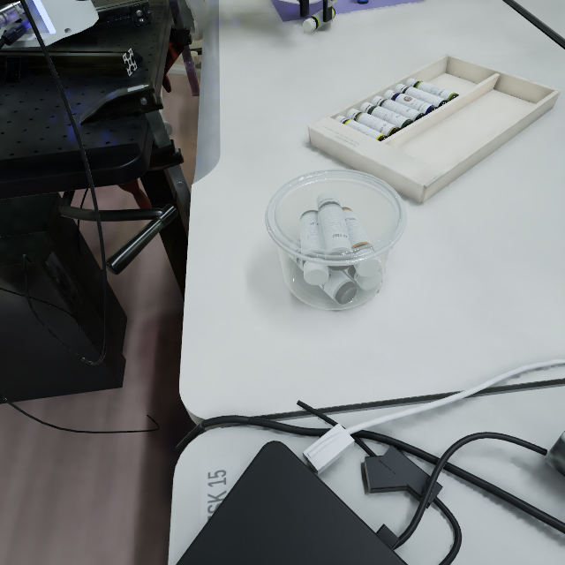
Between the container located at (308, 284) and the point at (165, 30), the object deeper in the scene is the point at (165, 30).
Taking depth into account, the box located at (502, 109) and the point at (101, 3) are 84 centimetres apart.
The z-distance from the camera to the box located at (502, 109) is 62 centimetres.
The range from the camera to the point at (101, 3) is 96 centimetres.
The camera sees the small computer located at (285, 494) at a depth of 28 centimetres.
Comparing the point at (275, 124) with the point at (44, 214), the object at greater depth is the point at (44, 214).
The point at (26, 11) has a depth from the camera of 37 centimetres.
